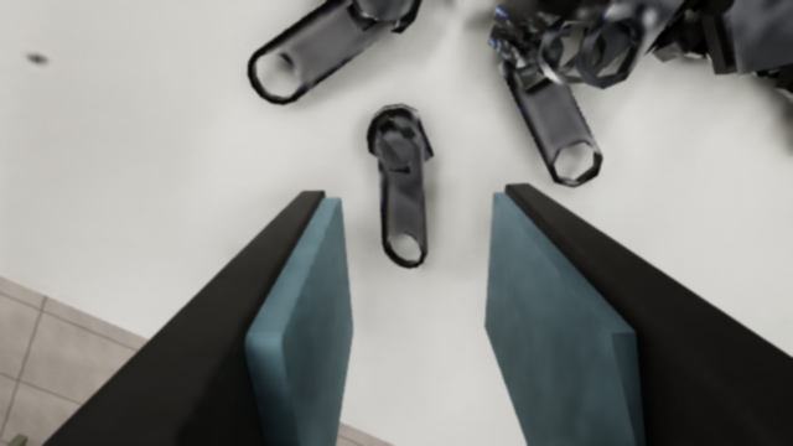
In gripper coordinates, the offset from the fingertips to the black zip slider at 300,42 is 2.0 centimeters to the left, 3.9 centimeters up and 1.0 centimeters forward.
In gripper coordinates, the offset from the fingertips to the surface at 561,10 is 2.4 centimeters to the right, 4.3 centimeters up and 0.9 centimeters forward.
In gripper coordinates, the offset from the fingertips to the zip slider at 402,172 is 0.3 centimeters to the left, 1.6 centimeters up and 0.9 centimeters forward.
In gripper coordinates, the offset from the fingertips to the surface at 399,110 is 0.3 centimeters to the left, 2.7 centimeters up and 1.0 centimeters forward.
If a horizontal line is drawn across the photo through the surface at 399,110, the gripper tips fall below it.
